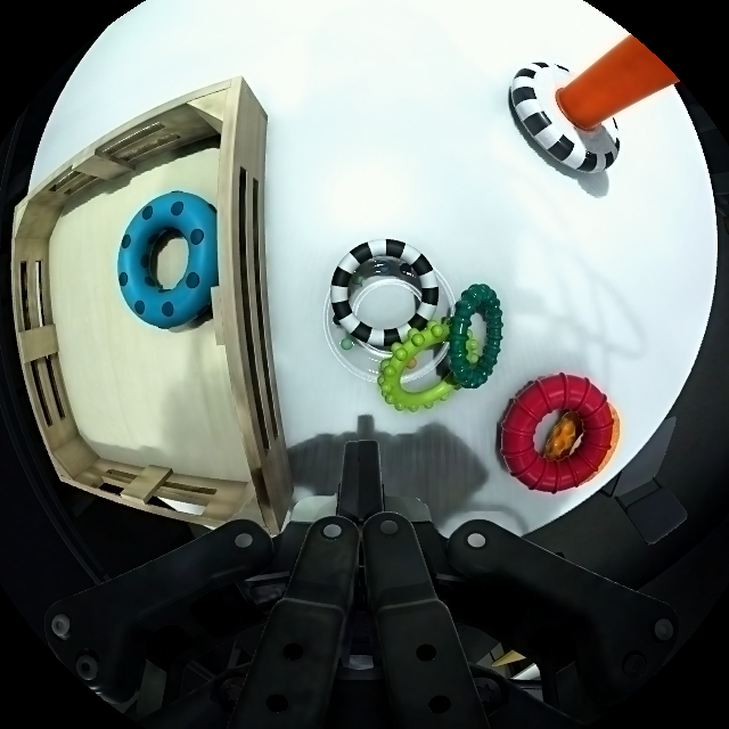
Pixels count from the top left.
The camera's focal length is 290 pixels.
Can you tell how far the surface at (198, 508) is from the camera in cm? 23.9 cm
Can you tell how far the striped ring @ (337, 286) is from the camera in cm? 15.3 cm
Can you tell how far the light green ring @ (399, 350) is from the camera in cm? 15.3 cm
